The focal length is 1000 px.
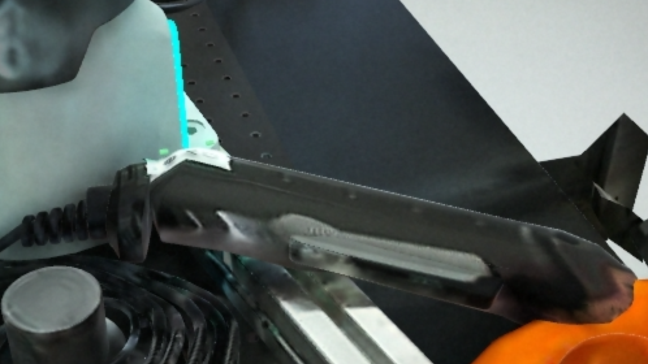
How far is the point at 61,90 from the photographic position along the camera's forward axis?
444 mm

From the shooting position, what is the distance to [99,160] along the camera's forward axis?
47.2 centimetres

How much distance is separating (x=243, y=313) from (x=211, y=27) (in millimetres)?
324

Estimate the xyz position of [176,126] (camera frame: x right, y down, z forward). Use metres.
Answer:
(-0.075, -0.028, 0.513)

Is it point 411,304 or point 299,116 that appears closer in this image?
point 411,304

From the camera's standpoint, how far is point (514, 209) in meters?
0.61

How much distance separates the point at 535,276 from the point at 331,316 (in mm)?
100

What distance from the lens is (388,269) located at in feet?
1.49

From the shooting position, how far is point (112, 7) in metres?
0.44

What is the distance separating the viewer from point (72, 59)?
17.22 inches

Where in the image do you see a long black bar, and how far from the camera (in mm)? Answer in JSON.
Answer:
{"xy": [562, 287], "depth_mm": 481}

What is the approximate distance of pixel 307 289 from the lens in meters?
0.49

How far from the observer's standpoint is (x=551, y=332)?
0.48 m

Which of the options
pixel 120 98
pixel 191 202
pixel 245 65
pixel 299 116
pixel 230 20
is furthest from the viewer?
pixel 230 20

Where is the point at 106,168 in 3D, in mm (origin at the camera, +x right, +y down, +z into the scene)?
(-103, -6, 476)

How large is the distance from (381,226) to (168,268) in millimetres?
136

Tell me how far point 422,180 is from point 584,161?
0.385 feet

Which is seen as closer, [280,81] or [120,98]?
[120,98]
